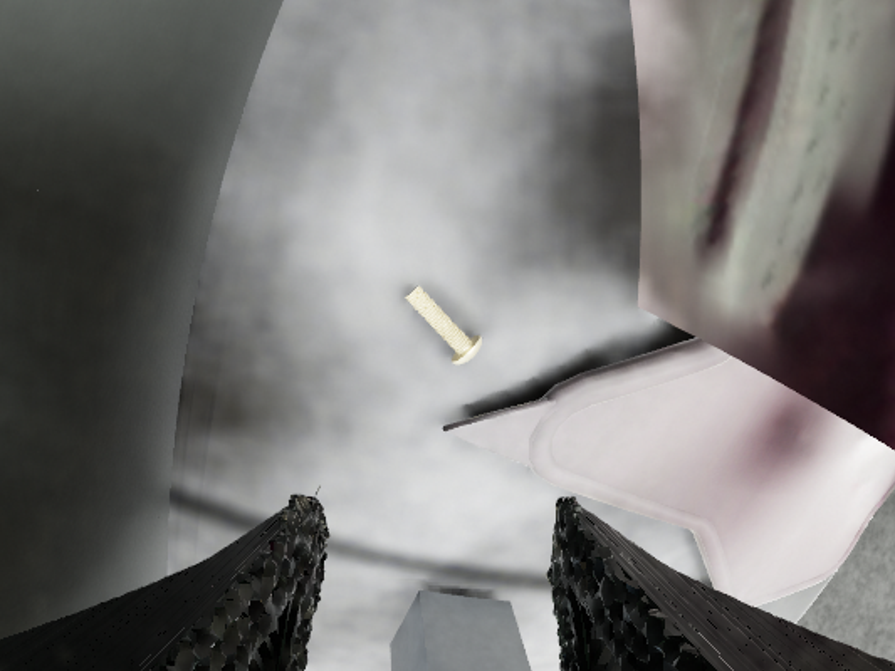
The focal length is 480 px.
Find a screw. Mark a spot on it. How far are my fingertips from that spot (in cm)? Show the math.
Where the fingertips would meet: at (437, 525), depth: about 9.1 cm
Screw: at (454, 332), depth: about 14.7 cm
Forward = object depth - fingertip depth = 14.7 - 9.1 = 5.6 cm
Right of the fingertips: about 0.6 cm
Down from the fingertips: about -3.6 cm
Straight-line distance = sqrt(forward^2 + right^2 + down^2) = sqrt(5.6^2 + 0.6^2 + (-3.6)^2) = 6.7 cm
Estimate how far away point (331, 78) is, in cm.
13.4
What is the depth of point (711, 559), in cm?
18.2
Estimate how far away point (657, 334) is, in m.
0.163
